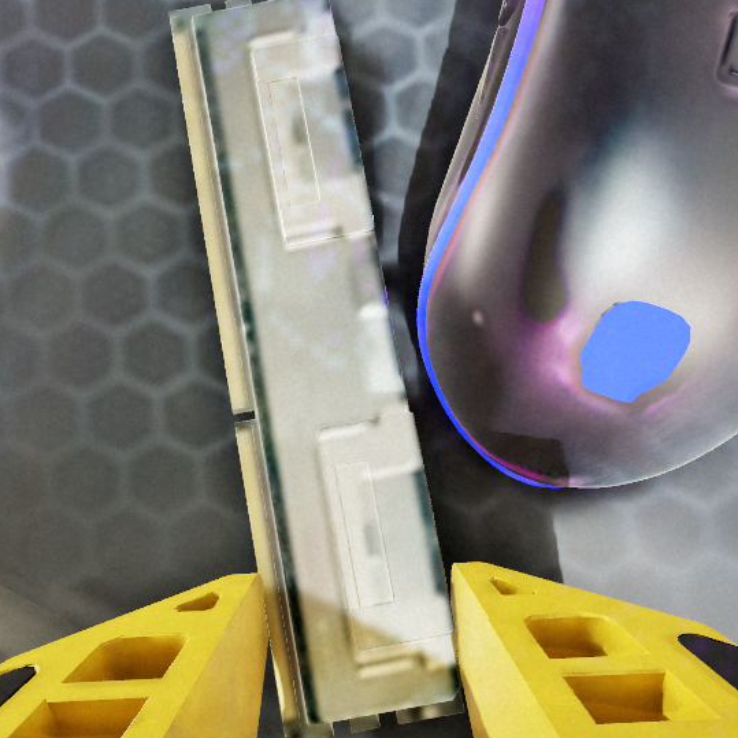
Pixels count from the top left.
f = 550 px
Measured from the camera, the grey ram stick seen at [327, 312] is 97 mm away.
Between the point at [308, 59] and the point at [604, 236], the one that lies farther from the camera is the point at [308, 59].
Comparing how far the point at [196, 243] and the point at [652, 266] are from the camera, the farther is the point at [196, 243].
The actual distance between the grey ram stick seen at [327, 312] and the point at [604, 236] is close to 45 mm.
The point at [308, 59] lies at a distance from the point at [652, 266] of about 71 mm.
